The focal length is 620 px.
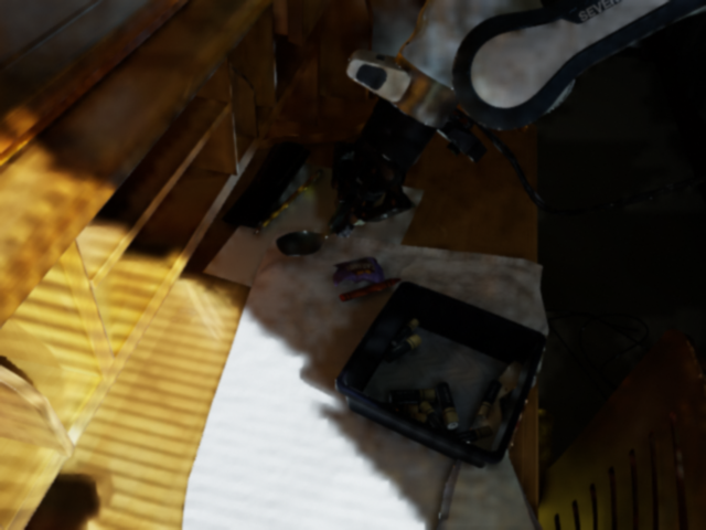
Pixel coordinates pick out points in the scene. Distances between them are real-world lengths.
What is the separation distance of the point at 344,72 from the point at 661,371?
2.211ft

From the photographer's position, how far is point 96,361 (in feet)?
1.492

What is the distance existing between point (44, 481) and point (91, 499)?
0.553ft

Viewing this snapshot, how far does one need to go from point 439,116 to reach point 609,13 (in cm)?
20.9

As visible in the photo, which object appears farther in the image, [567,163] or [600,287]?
[567,163]

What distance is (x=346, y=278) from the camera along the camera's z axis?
2.512 feet

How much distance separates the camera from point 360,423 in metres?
0.632

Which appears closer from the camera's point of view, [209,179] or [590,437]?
[209,179]

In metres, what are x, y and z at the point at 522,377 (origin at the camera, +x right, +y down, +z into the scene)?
(0.177, 0.117, 0.649)

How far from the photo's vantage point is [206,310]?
2.425ft

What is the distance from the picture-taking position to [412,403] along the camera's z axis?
0.650 metres

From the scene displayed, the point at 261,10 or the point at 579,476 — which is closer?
the point at 261,10

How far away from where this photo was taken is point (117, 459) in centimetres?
59.5

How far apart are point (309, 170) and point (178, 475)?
1.691ft

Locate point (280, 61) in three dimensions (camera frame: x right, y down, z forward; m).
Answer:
(-0.101, -0.285, 0.872)

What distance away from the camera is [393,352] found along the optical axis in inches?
26.82

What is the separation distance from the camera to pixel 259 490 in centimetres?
57.7
